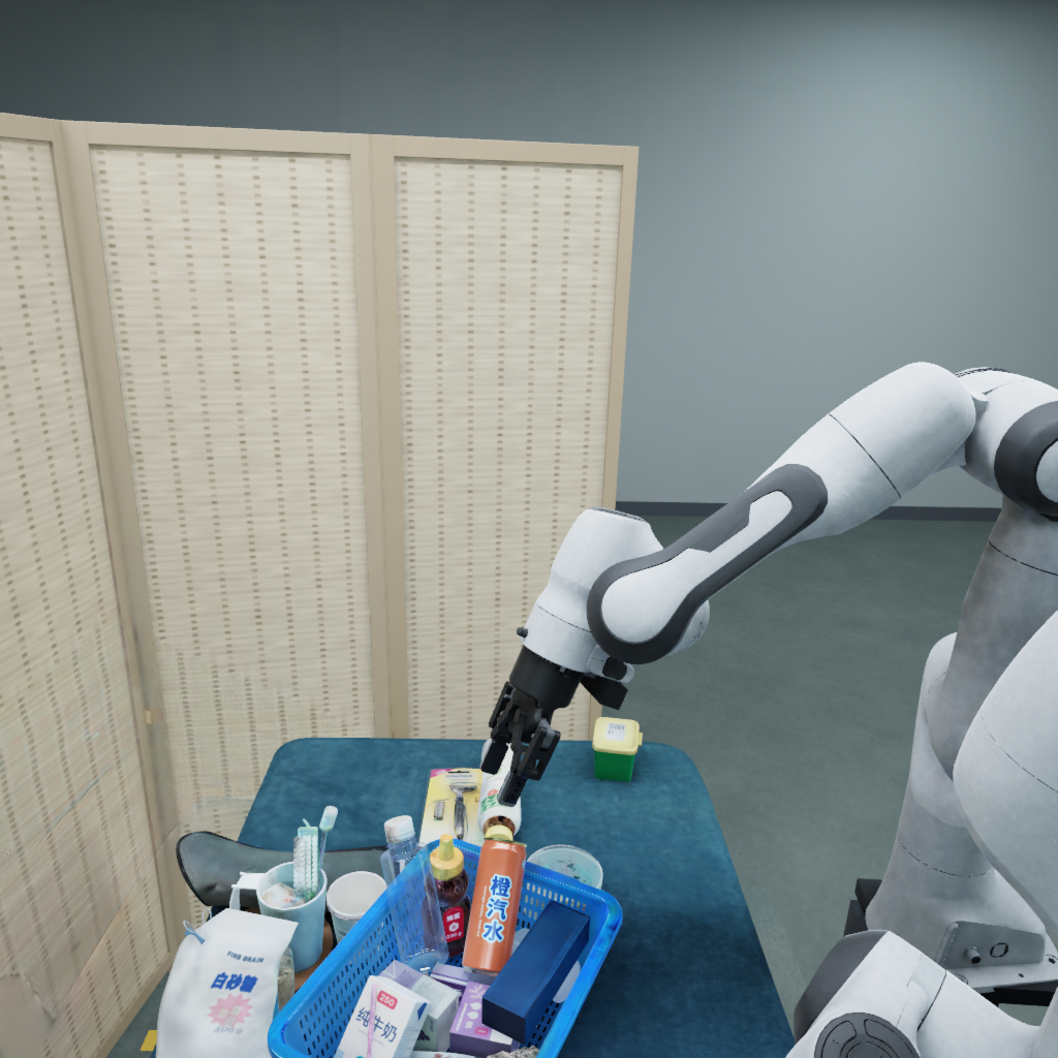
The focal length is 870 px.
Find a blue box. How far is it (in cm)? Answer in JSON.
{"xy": [559, 944], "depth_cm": 98.6}
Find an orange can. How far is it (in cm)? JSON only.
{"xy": [496, 859], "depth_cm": 103.3}
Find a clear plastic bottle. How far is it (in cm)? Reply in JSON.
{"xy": [404, 900], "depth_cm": 99.9}
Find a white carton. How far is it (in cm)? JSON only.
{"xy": [386, 1018], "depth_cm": 89.5}
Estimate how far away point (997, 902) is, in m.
1.035
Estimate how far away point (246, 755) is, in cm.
185.9
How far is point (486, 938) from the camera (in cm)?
99.8
